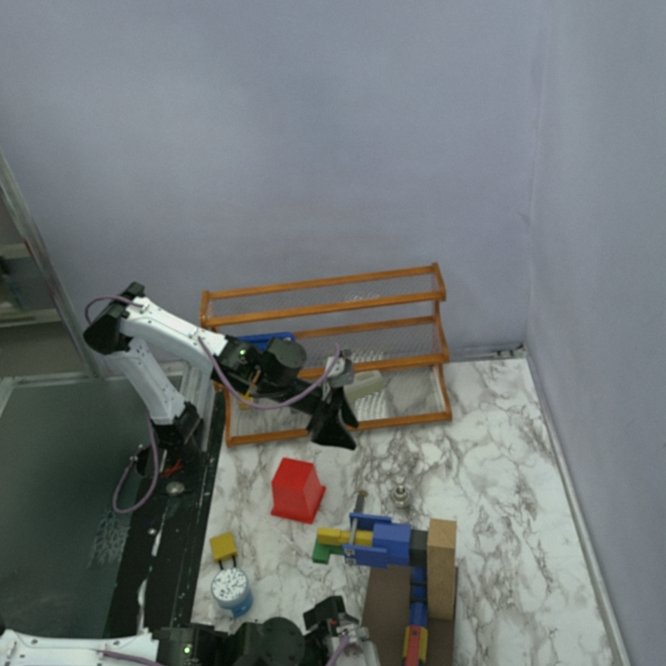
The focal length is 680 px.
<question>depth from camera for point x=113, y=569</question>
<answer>1.29 m</answer>
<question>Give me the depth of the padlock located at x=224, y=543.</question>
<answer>1.28 m</answer>
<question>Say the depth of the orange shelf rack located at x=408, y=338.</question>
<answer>1.45 m</answer>
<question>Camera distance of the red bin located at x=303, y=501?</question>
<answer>1.29 m</answer>
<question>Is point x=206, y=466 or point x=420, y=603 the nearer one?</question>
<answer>Point x=420, y=603</answer>
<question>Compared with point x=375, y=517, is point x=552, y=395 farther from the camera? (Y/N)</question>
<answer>Y</answer>
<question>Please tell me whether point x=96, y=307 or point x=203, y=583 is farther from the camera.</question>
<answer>Point x=96, y=307</answer>
